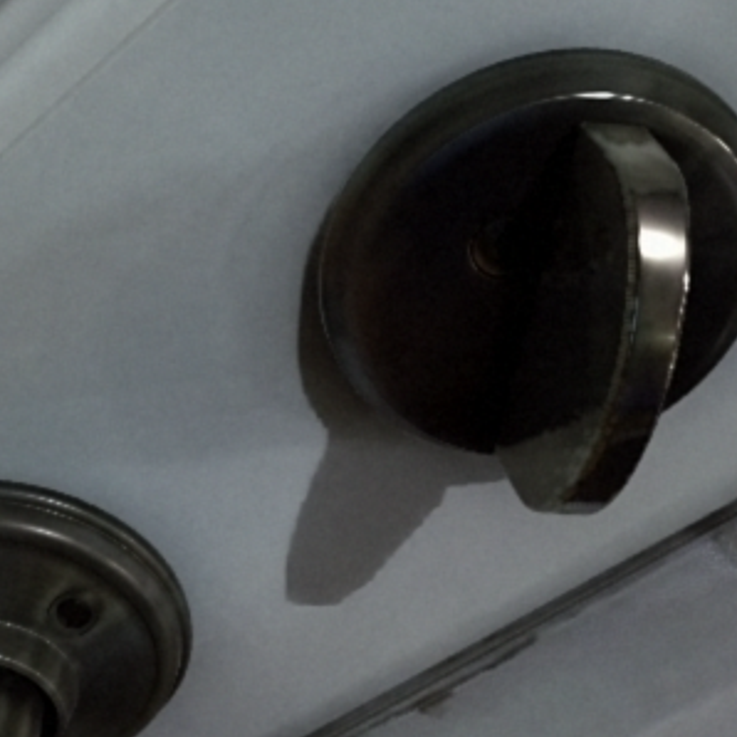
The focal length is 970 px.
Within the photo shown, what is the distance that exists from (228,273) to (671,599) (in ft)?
0.32

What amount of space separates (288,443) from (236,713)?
0.07 m

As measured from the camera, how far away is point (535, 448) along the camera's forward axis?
129 millimetres

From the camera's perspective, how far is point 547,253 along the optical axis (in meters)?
0.13

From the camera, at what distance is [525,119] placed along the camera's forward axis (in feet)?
0.40

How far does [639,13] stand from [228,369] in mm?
74

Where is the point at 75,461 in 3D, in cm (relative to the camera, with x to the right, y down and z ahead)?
(-4.7, 1.5, 15.2)

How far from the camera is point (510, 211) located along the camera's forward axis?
0.13 m

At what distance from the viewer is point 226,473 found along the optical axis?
0.16m

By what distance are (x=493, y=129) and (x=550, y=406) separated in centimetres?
3.5

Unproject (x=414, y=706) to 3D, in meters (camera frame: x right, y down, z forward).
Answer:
(0.008, 0.063, 0.192)

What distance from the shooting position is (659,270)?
0.11 m

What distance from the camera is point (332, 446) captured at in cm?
15.7

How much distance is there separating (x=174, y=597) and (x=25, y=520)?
0.100 ft

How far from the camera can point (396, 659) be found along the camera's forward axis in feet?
0.61

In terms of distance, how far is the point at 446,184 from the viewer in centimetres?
12.4

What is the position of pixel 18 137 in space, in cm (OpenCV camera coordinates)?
(-4.7, -3.1, 12.3)

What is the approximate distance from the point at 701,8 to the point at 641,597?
0.330 ft
